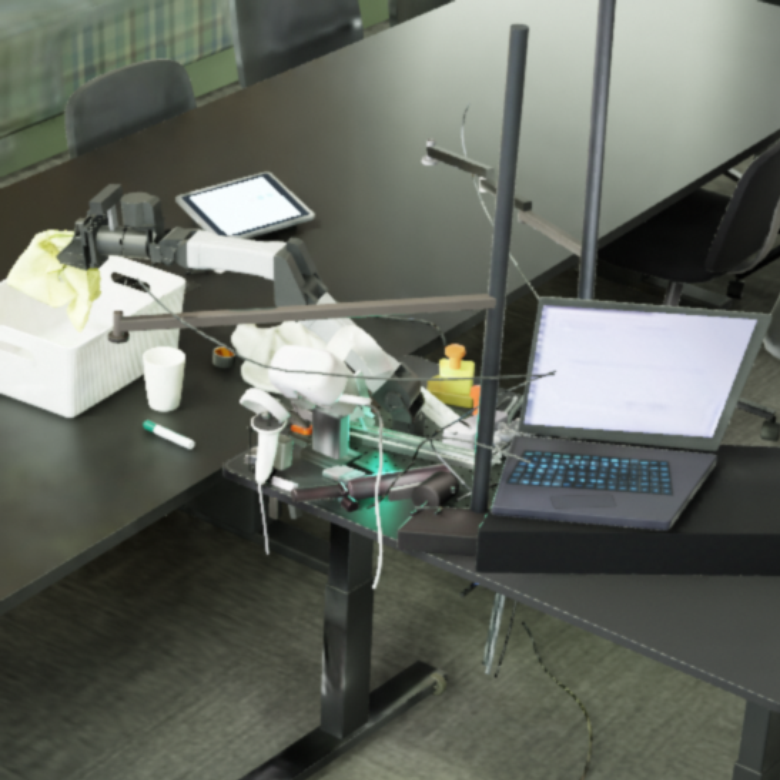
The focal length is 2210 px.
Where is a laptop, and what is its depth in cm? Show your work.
Pixel: (695, 382)
Edge pixels: (529, 362), (745, 383)
Size in pixels = sqrt((745 - 529)^2 + (383 - 362)^2) = 217 px
Actual size: about 38.9 cm
Distance = focal length * actual size / size in pixels = 2210 * 38.9 / 217 = 396.2 cm
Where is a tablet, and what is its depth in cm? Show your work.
Pixel: (233, 201)
Edge pixels: (192, 224), (294, 196)
Size in pixels = sqrt((294 - 192)^2 + (224 - 196)^2) = 106 px
Actual size: about 24.6 cm
Distance = focal length * actual size / size in pixels = 2210 * 24.6 / 106 = 512.9 cm
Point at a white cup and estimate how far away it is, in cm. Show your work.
Pixel: (161, 358)
Edge pixels: (163, 346), (163, 412)
Size in pixels = 412 - 346 = 66 px
Actual size: about 12.9 cm
Distance = focal length * actual size / size in pixels = 2210 * 12.9 / 66 = 432.0 cm
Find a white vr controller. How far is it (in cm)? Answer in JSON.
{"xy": [267, 414], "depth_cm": 400.2}
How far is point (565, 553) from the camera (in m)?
3.801
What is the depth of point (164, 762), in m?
4.552
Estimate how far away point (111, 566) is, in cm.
516.7
